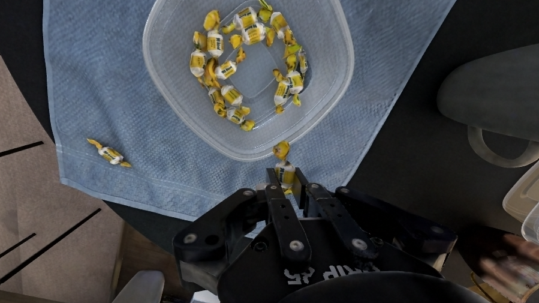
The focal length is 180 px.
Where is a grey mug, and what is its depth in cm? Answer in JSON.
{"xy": [526, 84], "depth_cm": 15.6}
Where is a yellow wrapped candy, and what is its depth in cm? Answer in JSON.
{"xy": [286, 170], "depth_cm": 15.8}
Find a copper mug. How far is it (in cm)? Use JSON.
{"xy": [523, 272], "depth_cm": 25.4}
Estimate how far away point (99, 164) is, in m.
0.26
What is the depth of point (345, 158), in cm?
26.9
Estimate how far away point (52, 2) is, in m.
0.19
